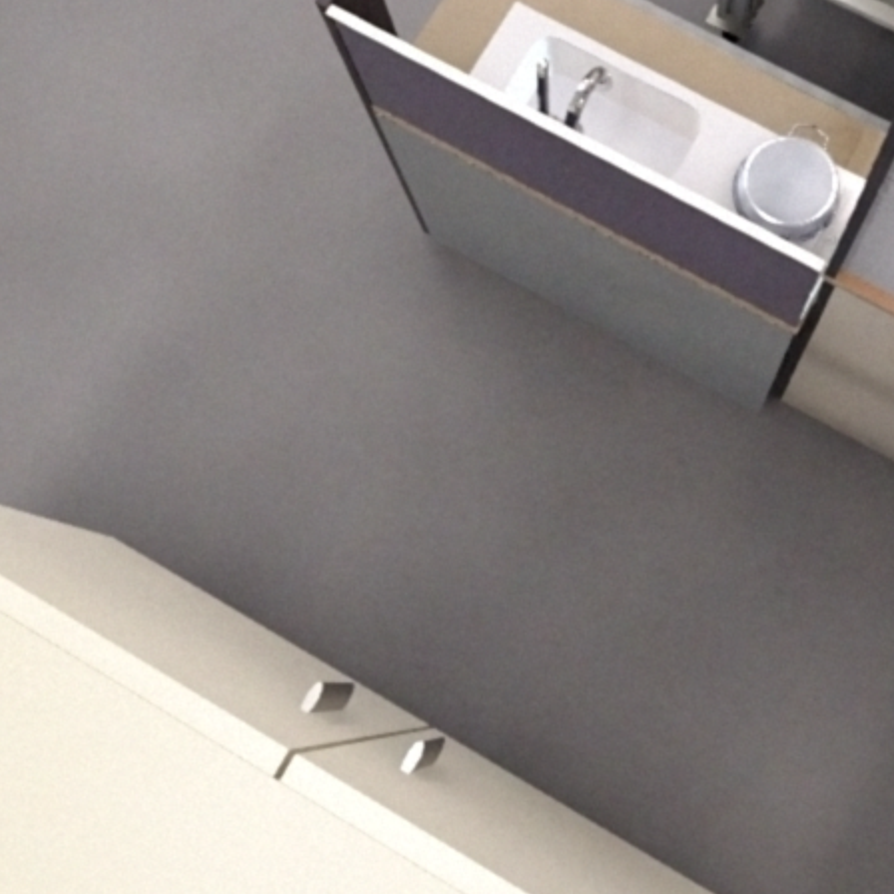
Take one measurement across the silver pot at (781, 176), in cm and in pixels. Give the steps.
Actual span ≈ 9.7 cm
Edges: (734, 202), (837, 172)
Span in the image = √((837 − 734)² + (202 − 172)²) = 107 px
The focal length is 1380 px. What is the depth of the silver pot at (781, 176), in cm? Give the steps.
Distance from the camera = focal length × actual span / span in the image = 1380 × 9.7 / 107 = 125.1 cm
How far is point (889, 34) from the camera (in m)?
1.905
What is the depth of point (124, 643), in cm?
100.3
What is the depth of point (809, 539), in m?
1.711
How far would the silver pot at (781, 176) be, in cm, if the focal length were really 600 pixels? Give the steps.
Distance from the camera = focal length × actual span / span in the image = 600 × 9.7 / 107 = 54.4 cm
